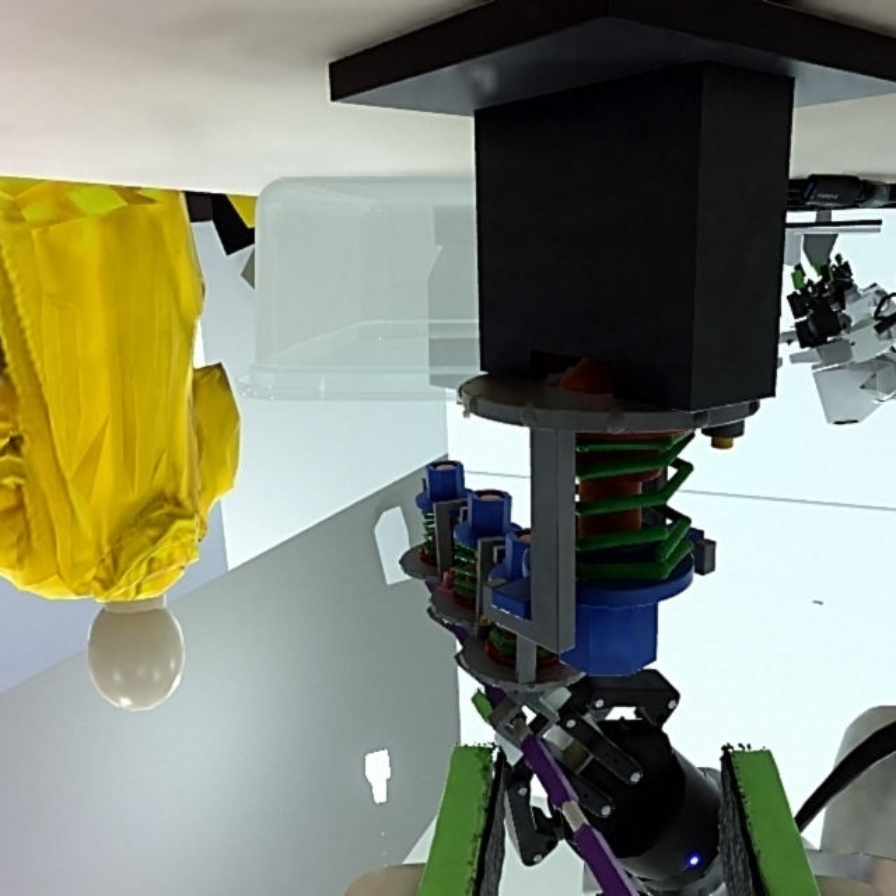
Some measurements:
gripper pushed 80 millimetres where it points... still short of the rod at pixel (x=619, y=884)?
Yes.
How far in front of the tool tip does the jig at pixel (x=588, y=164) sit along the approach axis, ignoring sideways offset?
39 millimetres in the pointing direction.
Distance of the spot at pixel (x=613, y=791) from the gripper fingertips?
Around 362 millimetres to the spot at pixel (x=613, y=791).
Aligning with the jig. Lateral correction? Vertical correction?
You'd go 5 millimetres left and 110 millimetres up.
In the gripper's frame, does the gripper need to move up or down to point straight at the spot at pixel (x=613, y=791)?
Move the gripper down.
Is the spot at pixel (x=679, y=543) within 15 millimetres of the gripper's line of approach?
No.
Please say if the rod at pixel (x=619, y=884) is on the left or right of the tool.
The rod at pixel (x=619, y=884)? right.
